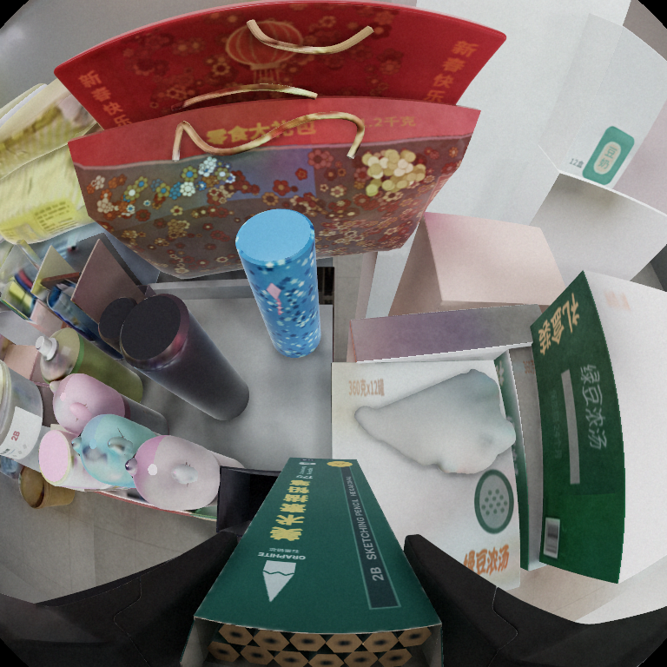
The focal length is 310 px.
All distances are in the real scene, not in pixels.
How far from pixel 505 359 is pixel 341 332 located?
1.578 m

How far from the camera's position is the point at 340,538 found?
85 mm

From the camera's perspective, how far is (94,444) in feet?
0.580

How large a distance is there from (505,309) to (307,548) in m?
0.370

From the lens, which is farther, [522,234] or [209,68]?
[522,234]

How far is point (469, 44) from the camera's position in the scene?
170mm

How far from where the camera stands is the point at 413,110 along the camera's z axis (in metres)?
0.232

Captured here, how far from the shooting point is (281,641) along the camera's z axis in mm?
39

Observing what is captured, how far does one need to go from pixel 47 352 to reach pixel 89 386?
77 mm

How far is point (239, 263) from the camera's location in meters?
0.398

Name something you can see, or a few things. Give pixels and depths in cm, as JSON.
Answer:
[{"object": "dark cylindrical tumbler", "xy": [157, 348], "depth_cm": 19.1}, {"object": "pale crumpled cloth", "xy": [422, 432], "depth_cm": 28.0}, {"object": "blue speckled cylinder", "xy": [285, 285], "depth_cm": 24.9}]

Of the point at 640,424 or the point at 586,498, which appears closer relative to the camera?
the point at 640,424

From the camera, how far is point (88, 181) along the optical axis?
0.213 m

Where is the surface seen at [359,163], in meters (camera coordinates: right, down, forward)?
(0.024, -0.155, 0.255)

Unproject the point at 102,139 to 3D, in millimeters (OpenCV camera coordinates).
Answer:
(-224, -188, 200)

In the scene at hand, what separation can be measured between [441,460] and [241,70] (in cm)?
41.0

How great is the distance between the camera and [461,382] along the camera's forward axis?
1.022ft

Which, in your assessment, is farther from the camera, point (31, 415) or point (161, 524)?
point (161, 524)
